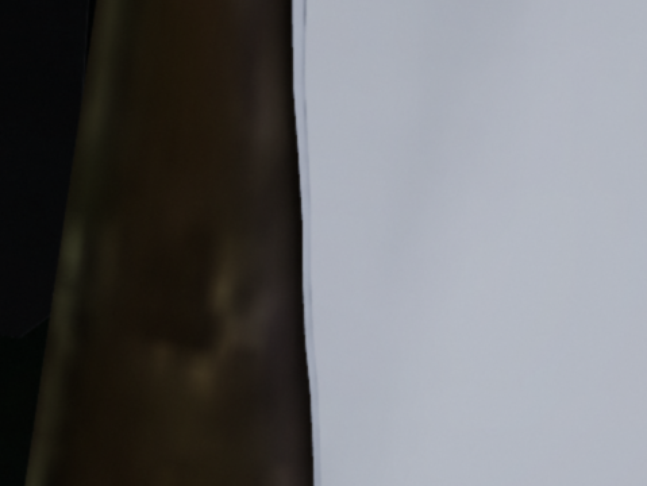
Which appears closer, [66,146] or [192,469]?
[192,469]

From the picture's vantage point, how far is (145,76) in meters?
0.143

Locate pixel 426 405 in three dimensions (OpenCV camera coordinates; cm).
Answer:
(2.5, 3.9, 15.9)

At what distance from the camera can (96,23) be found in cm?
14.0

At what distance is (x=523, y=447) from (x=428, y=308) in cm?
4.4

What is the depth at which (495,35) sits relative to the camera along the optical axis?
0.133 meters

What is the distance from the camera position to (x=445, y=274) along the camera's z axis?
14.9 cm

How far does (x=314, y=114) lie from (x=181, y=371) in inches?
2.94

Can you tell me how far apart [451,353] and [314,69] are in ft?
0.240

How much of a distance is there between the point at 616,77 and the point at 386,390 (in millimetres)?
87

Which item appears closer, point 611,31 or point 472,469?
point 611,31

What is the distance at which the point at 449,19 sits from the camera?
0.433 ft

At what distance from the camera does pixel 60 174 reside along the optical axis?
76.0 cm

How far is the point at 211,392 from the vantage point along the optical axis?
167 mm

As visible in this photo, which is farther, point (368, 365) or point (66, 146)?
point (66, 146)

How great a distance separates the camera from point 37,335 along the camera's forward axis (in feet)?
3.587

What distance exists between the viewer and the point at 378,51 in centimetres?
13.4

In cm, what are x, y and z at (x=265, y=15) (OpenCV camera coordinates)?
(-1.3, -5.0, 13.9)

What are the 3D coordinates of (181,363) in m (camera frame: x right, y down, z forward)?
(-0.036, 0.030, 0.165)

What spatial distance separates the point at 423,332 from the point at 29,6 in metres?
0.712

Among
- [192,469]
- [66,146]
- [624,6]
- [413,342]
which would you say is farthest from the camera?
[66,146]

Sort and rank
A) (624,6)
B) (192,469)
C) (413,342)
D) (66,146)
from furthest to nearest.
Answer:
(66,146)
(192,469)
(413,342)
(624,6)

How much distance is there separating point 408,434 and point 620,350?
0.177ft
